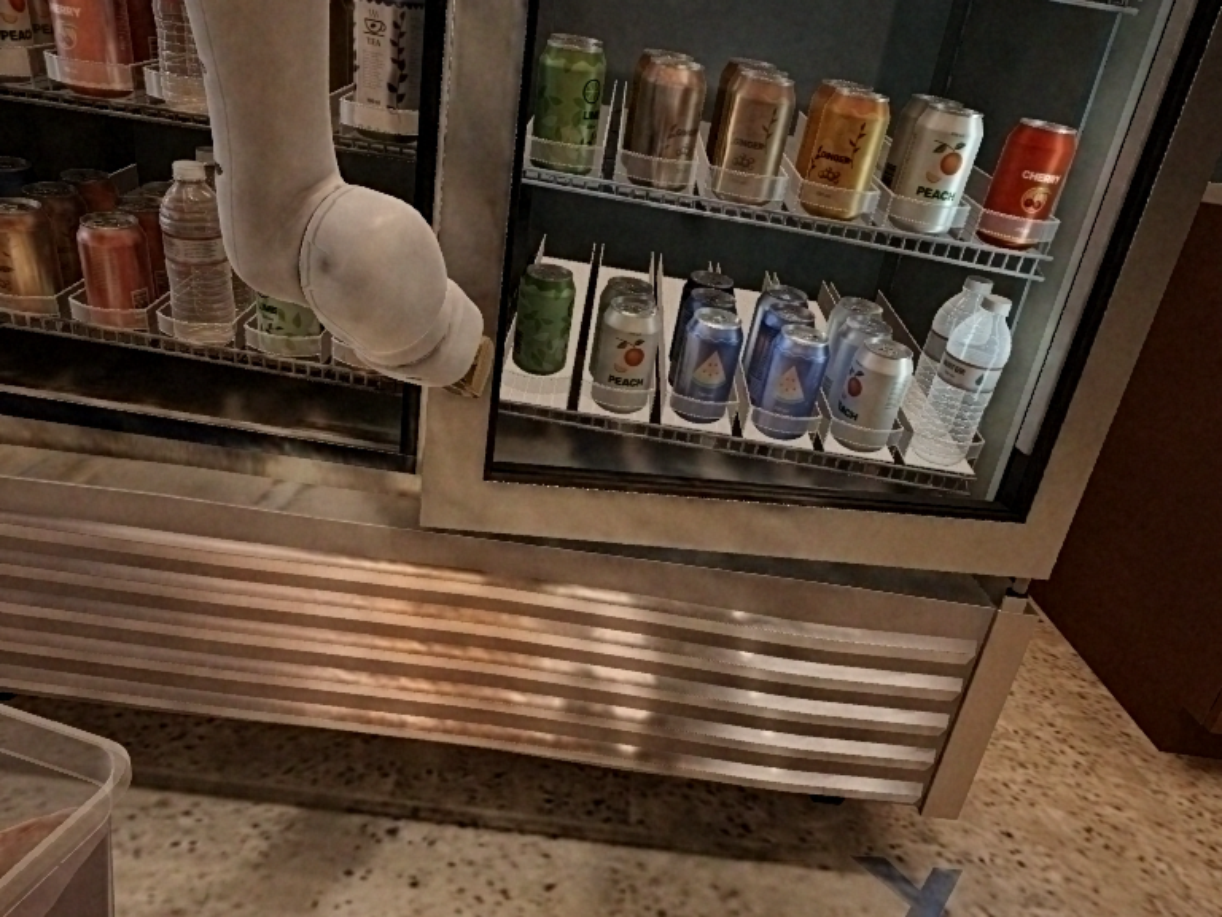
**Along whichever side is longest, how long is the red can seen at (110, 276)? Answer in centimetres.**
roughly 10.8 centimeters

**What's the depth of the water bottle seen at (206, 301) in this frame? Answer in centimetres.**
roughly 91.2 centimeters

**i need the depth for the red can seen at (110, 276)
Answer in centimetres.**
roughly 90.0 centimeters

